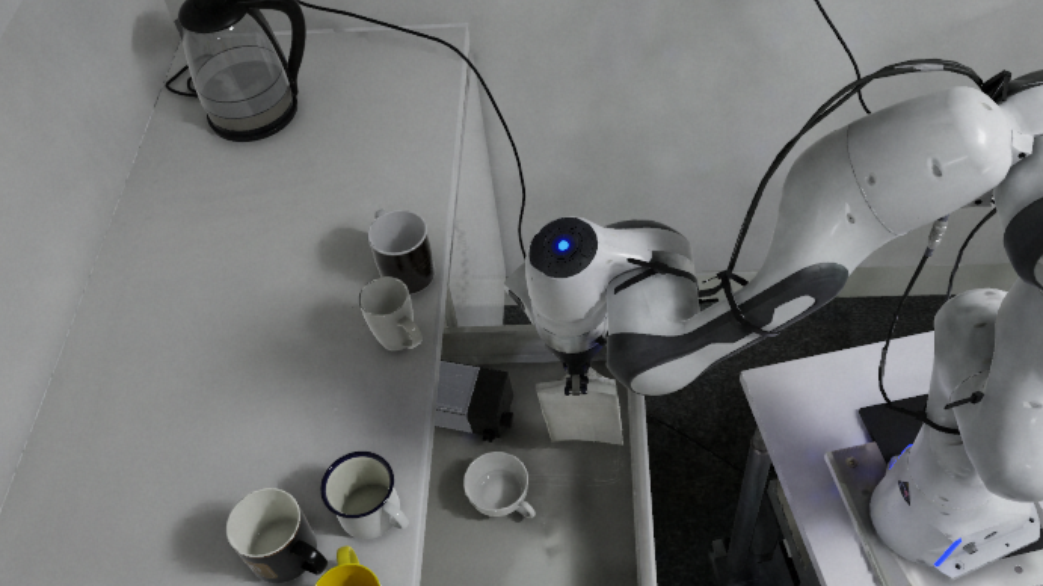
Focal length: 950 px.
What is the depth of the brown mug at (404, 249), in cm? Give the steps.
Real span ≈ 8.3 cm
Opposite edges: (374, 256), (429, 244)
Span in the image = √((429 - 374)² + (256 - 244)²) = 56 px
Depth = focal length · real span / span in the image = 950 · 8.3 / 56 = 140.8 cm
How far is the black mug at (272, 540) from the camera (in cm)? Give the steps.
Real span ≈ 12.1 cm
Opposite edges: (249, 494), (292, 579)
Span in the image = √((292 - 249)² + (579 - 494)²) = 95 px
Depth = focal length · real span / span in the image = 950 · 12.1 / 95 = 121.0 cm
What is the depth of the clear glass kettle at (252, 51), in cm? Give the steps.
Real span ≈ 20.4 cm
Opposite edges: (190, 71), (306, 34)
Span in the image = √((306 - 190)² + (71 - 34)²) = 122 px
Depth = focal length · real span / span in the image = 950 · 20.4 / 122 = 158.9 cm
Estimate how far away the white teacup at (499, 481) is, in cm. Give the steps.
Real span ≈ 10.3 cm
Opposite edges: (499, 451), (499, 516)
Span in the image = 516 - 451 = 65 px
Depth = focal length · real span / span in the image = 950 · 10.3 / 65 = 150.5 cm
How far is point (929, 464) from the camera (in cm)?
115.1
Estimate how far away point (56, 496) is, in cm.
128.6
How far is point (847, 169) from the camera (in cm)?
80.7
